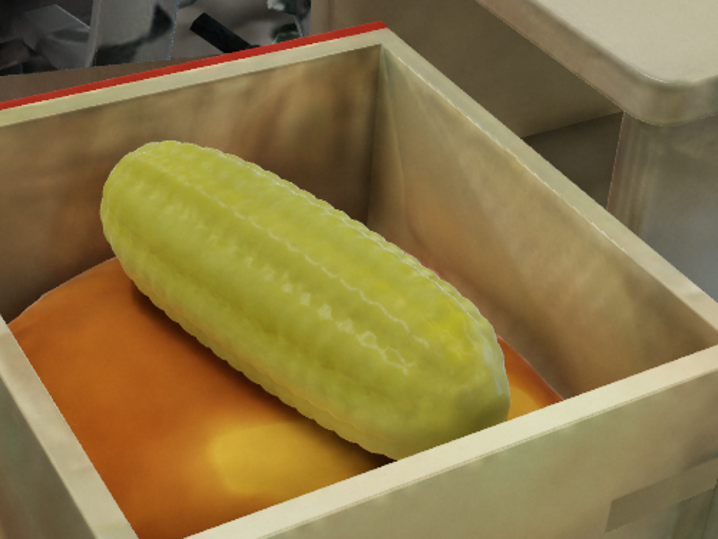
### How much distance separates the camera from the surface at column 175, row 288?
269 mm.

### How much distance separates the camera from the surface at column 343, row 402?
248 mm.

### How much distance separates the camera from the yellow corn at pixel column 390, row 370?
243 mm.

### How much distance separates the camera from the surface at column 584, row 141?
456 mm.

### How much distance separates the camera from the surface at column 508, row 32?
429 mm.

